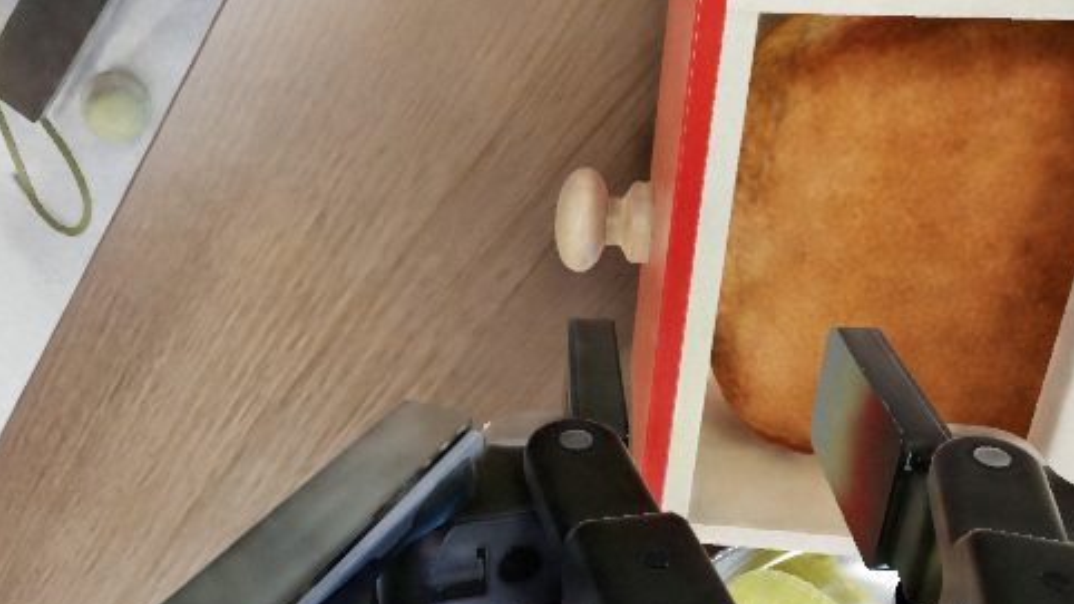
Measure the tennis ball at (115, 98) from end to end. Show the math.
Real size ≈ 6.3 cm
Edges: (115, 71), (115, 142)
Apparent size = 142 - 71 = 71 px
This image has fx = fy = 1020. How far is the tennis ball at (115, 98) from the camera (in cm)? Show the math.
Depth = focal length × real size / apparent size = 1020 × 6.3 / 71 = 90.5 cm
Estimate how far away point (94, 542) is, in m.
0.358
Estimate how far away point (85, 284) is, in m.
0.308
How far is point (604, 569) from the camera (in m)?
0.095
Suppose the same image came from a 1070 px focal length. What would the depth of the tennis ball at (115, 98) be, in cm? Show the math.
Depth = focal length × real size / apparent size = 1070 × 6.3 / 71 = 94.9 cm
